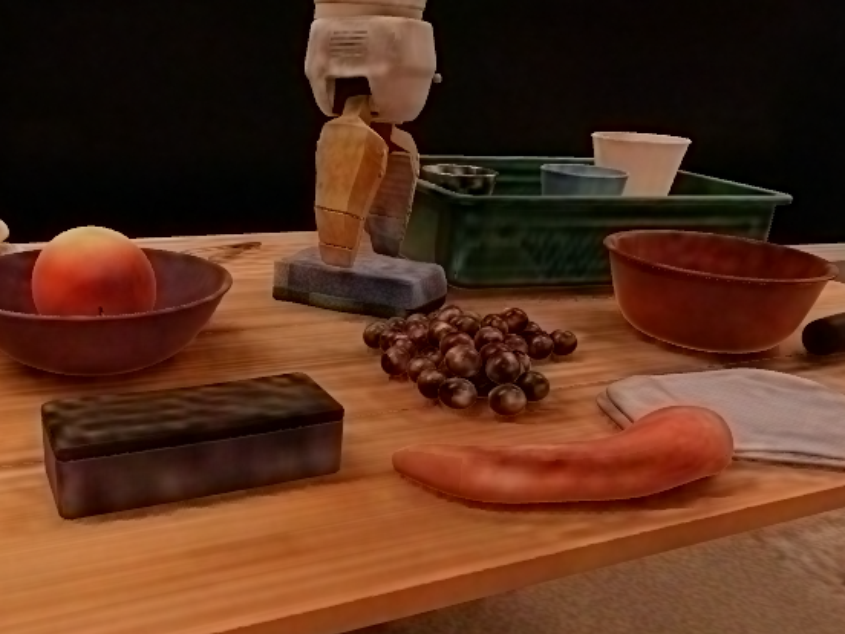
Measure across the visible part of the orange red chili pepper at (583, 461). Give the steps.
Real span ~ 14.3 cm
Edges: (427, 485), (733, 439)
Span in the image = sqrt((733 - 427)**2 + (485 - 439)**2) = 309 px
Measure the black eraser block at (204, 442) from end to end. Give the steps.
Real span ~ 12.7 cm
Edges: (44, 461), (342, 427)
Span in the image = sqrt((342 - 44)**2 + (461 - 427)**2) = 300 px
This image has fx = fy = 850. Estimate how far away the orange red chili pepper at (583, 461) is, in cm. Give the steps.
Distance = focal length * real span / span in the image = 850 * 14.3 / 309 = 39.3 cm
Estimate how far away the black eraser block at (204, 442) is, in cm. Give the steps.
Distance = focal length * real span / span in the image = 850 * 12.7 / 300 = 36.0 cm
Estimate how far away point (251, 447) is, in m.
0.36
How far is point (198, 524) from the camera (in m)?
0.34
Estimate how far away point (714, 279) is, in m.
0.53
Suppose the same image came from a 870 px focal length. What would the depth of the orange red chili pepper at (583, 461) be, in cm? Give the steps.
Distance = focal length * real span / span in the image = 870 * 14.3 / 309 = 40.3 cm
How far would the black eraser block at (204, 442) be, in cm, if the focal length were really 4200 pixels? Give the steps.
Distance = focal length * real span / span in the image = 4200 * 12.7 / 300 = 177.8 cm
